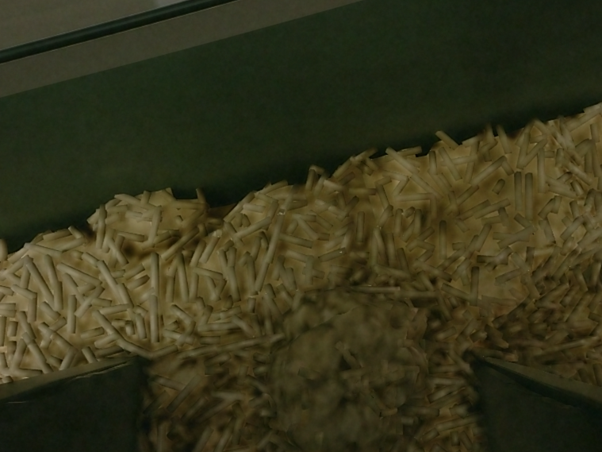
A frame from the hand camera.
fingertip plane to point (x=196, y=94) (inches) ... 0.6
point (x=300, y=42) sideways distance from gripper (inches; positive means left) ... 0.1
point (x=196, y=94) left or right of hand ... left
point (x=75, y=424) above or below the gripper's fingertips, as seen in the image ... below
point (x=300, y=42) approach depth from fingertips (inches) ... 0.7
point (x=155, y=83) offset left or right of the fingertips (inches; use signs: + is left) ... 1.0
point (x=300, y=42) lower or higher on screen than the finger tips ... higher
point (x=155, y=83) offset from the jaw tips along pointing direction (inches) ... 0.5
